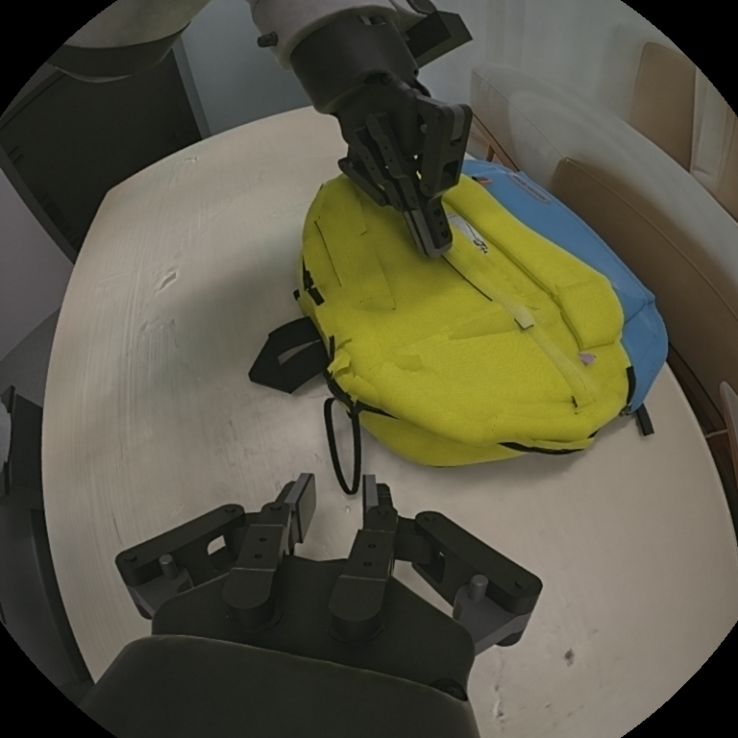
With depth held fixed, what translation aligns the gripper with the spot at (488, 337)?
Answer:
Move 8.4 centimetres right and 8.3 centimetres up to align with the spot at (488, 337).
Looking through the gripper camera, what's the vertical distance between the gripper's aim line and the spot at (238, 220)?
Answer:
23.9 centimetres up in the wrist view.
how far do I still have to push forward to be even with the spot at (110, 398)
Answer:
About 8.2 centimetres, forward only.
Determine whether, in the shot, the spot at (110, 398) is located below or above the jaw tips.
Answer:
The spot at (110, 398) appears above the jaw tips in the shot.
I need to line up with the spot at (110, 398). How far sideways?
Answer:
Estimate: 24.1 centimetres left.
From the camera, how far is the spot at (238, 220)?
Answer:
Around 33.2 centimetres.
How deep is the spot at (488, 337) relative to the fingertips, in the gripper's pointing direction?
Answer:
About 1.8 centimetres, forward only.
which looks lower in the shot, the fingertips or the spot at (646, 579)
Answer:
In the shot, the spot at (646, 579) appears lower than the fingertips.
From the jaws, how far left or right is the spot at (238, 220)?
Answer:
That's 14.7 centimetres left.
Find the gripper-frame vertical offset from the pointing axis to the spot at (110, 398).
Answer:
Nudge it 3.1 centimetres up.
